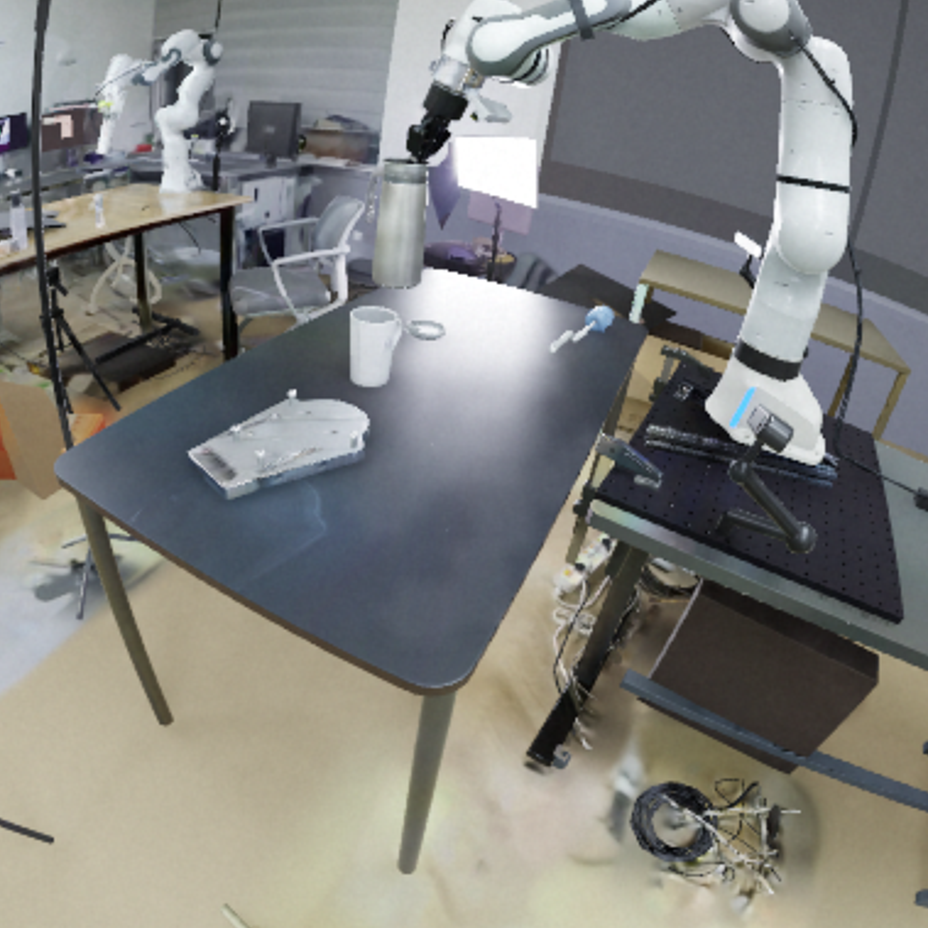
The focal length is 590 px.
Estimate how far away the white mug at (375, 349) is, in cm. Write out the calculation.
Physical size ≈ 14.7 cm
Endpoints: (375, 306), (375, 386)
Apparent size = 386 − 306 = 80 px
Depth = focal length × physical size ÷ apparent size = 590 × 14.7 ÷ 80 = 108.4 cm
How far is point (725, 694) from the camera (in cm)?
122.1
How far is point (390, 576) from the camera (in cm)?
67.2
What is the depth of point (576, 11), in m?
0.678
